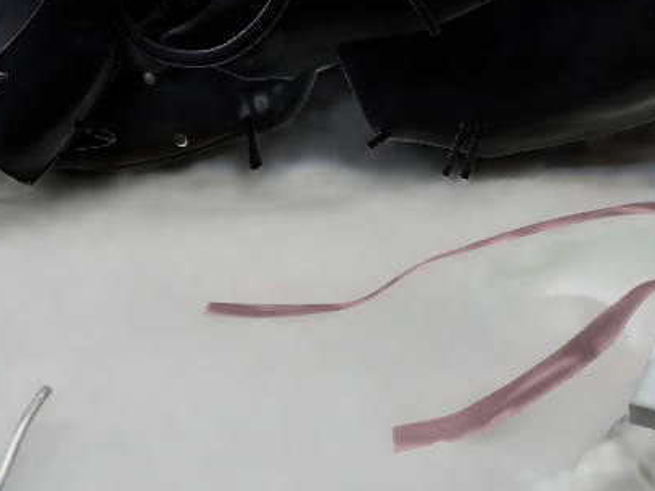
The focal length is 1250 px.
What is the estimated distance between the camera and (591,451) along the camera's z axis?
640 mm

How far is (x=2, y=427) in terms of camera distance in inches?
28.72

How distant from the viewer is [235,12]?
0.775 metres

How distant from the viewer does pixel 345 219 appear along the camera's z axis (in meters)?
0.816

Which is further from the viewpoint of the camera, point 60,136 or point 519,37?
point 60,136

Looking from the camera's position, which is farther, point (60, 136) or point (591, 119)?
point (60, 136)

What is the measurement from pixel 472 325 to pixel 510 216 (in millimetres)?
98

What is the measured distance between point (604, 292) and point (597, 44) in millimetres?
148

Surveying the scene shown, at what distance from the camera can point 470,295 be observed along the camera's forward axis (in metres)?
0.745

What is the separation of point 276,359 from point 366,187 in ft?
0.520

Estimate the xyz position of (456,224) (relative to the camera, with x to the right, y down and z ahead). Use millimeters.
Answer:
(82, -13, 794)

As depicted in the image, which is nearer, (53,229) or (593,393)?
(593,393)

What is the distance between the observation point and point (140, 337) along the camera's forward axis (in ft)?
2.512

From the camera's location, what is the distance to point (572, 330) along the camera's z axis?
71.0 centimetres

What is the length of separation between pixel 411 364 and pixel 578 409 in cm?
10.0

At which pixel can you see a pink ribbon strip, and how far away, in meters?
(575, 351), 0.623 meters

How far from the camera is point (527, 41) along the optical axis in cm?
78.0

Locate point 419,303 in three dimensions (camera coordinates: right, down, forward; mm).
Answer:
(55, 35, 747)

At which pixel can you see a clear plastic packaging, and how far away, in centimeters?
(638, 478), 62.0 centimeters
